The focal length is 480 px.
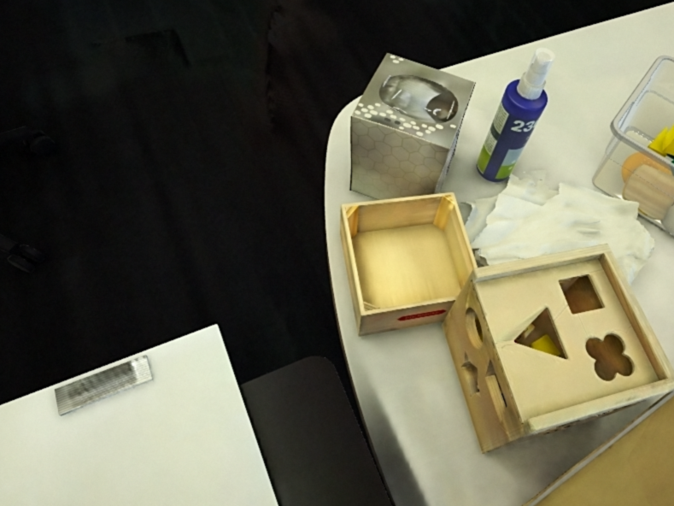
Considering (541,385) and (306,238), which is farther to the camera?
(306,238)

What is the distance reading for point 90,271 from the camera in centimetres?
139.9

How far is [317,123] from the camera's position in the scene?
1666mm

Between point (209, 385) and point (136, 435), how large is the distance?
1.98 inches

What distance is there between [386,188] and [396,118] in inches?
4.02

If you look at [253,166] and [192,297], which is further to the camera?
[253,166]

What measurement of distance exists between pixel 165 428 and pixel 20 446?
0.082 m

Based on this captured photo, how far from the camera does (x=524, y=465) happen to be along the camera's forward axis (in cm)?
45.5

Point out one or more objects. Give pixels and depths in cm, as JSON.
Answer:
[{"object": "small wooden tray", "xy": [419, 255], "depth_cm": 56.4}, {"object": "wooden shape sorter box", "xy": [587, 389], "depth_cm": 36.2}, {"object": "blue spray bottle", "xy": [498, 156], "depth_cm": 57.8}]

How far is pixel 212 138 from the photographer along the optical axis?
63.94 inches

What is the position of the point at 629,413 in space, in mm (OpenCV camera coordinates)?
(319, 176, 475)

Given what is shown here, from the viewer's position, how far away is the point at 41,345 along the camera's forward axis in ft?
4.276

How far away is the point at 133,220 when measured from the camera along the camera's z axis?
147.6 centimetres

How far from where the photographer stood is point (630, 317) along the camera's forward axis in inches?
15.25

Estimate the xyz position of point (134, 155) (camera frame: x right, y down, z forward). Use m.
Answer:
(-0.601, -0.302, 1.588)

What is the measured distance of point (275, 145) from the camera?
5.299ft

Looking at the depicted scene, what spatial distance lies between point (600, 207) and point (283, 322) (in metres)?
0.923

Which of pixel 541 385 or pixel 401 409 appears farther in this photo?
pixel 401 409
